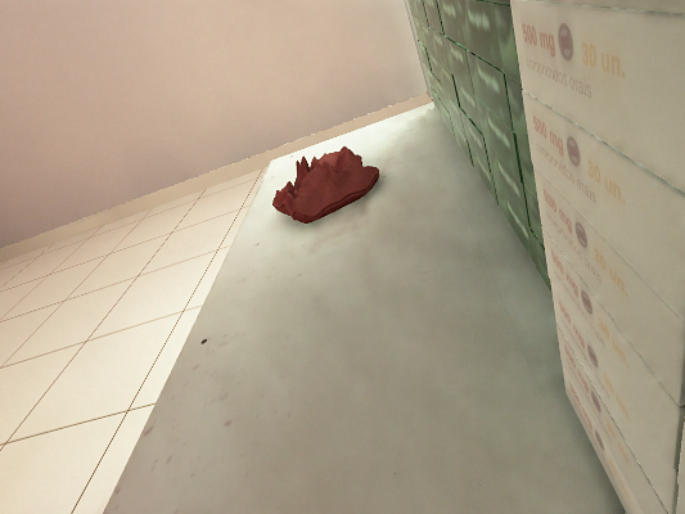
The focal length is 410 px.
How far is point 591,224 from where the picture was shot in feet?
0.287

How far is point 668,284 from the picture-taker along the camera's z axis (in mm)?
63

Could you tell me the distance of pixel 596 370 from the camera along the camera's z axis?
118 mm

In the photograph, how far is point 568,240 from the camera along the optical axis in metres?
0.107

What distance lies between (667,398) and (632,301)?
0.019 meters

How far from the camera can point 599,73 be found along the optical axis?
0.215ft

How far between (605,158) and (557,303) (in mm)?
83

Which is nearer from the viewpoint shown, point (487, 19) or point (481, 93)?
point (487, 19)

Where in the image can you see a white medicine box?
[643,323]

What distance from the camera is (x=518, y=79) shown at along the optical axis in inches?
6.48

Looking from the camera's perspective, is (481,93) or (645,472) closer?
(645,472)

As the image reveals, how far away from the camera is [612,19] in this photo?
5.8cm

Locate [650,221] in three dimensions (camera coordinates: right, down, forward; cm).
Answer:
(4.9, -0.6, 6.3)

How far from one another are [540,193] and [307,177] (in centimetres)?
34.5

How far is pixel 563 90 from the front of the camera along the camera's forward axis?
0.082m

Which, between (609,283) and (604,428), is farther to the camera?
(604,428)

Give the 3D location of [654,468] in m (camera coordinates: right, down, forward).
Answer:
(0.075, 0.051, 0.095)

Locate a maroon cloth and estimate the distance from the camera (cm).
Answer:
[311,184], 43.3 cm

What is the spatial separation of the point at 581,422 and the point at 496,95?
15.8 centimetres
